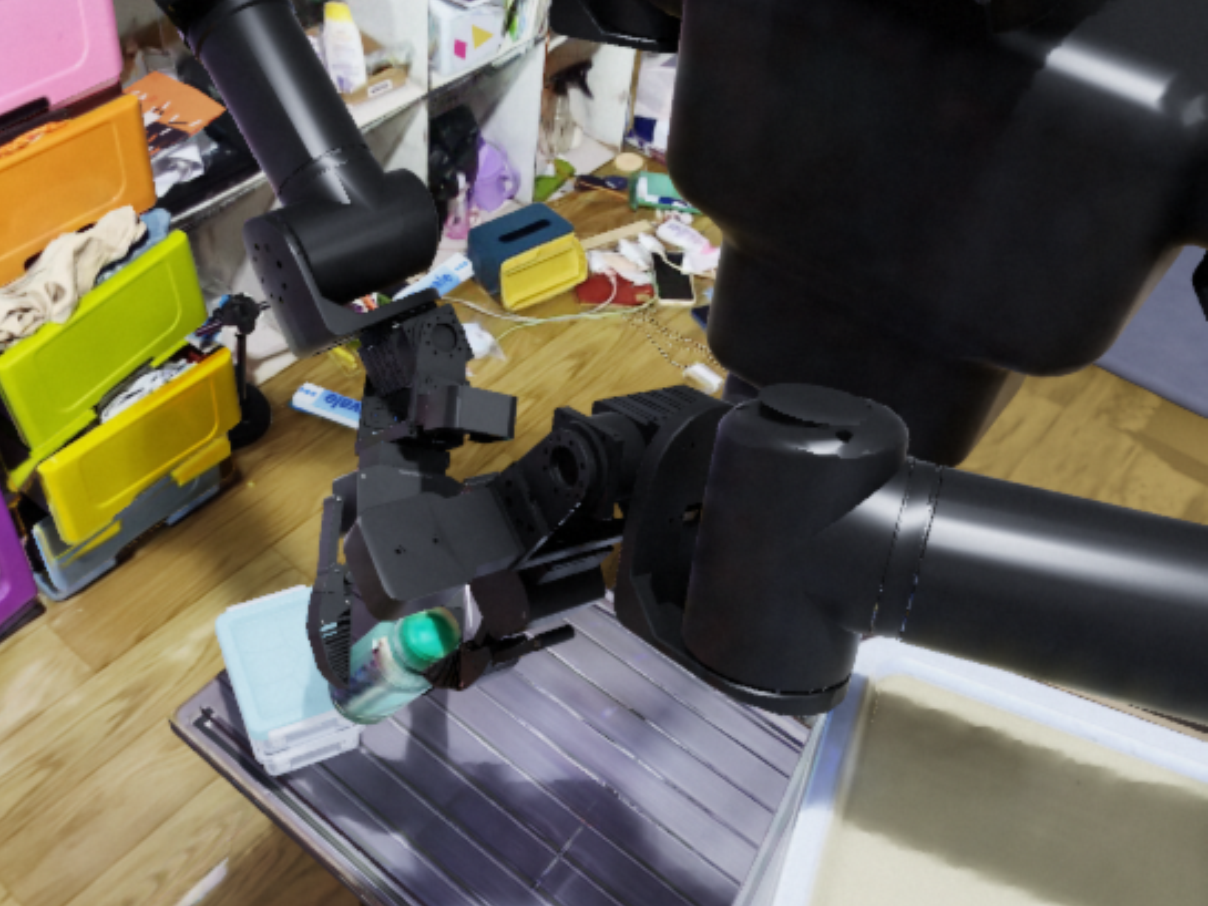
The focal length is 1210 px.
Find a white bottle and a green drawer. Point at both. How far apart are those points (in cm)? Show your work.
White bottle: at (353, 69), depth: about 199.2 cm
Green drawer: at (105, 317), depth: about 152.5 cm
Gap across the image: about 53.4 cm
Depth gap = 199.2 - 152.5 = 46.7 cm
Distance = sqrt(gap across the image^2 + depth gap^2) = sqrt(53.4^2 + 46.7^2) = 70.9 cm
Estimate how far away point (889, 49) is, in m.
0.692
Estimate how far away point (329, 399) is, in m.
2.078
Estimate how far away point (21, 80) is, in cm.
136.7
